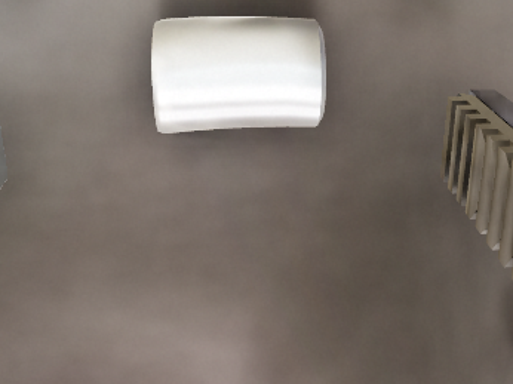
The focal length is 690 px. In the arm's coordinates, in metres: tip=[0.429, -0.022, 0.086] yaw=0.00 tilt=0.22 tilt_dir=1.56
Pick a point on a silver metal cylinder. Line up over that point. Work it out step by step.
Silver metal cylinder: at (232, 71)
Spot straight below the gripper: (229, 123)
Offset right in the picture ~ 0.001 m
Offset up in the picture ~ 0.009 m
Picture right, in the arm's axes = (cos(yaw), sin(yaw)) = (cos(0.00), sin(0.00)) = (1.000, 0.000)
Picture up, in the arm's axes = (-sin(yaw), cos(yaw)) = (0.000, 1.000)
Move = offset right * picture right + offset up * picture up = 0.001 * (1.000, 0.000) + 0.009 * (0.000, 1.000) = (0.001, 0.009) m
Target = tip + move = (0.429, -0.022) + (0.001, 0.009) = (0.430, -0.013) m
Distance to move = sqrt(0.001**2 + 0.009**2) = 0.009 m
Already lined up (within 0.02 m)? 0.009 < 0.02, so yes
